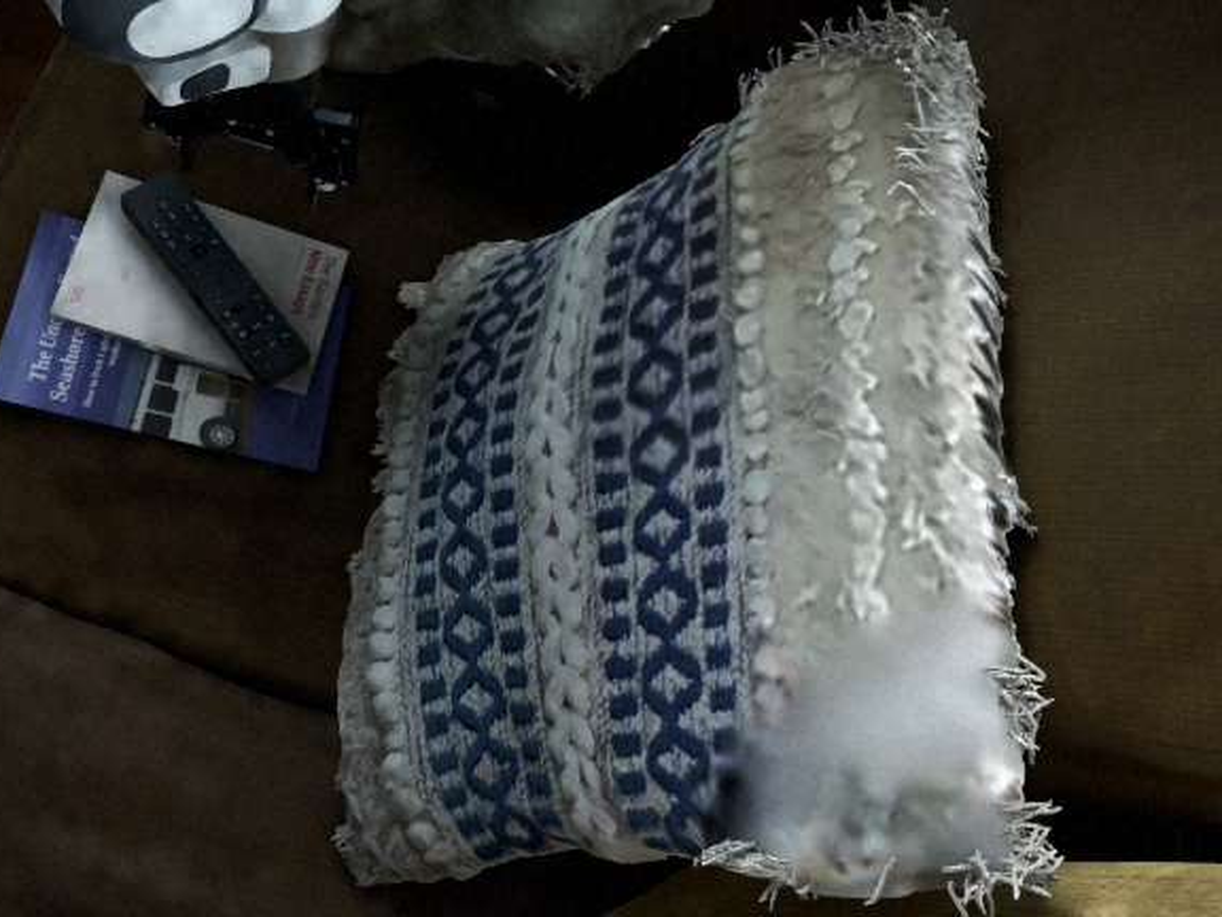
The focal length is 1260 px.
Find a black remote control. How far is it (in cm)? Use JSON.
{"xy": [270, 338], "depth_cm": 89.5}
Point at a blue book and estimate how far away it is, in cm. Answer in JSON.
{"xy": [128, 391], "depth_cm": 88.0}
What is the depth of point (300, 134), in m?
0.84
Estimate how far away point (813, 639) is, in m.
0.62
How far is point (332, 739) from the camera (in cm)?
86.1
